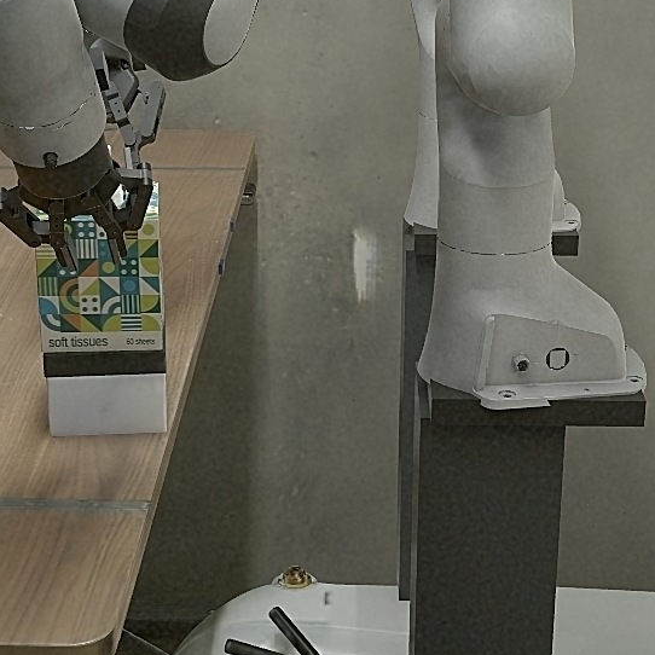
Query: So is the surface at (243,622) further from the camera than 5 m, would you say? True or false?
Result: False.
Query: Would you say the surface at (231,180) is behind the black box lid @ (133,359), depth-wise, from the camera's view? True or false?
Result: True.
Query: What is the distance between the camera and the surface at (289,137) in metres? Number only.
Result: 2.6
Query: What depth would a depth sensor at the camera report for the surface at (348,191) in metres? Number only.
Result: 2.6
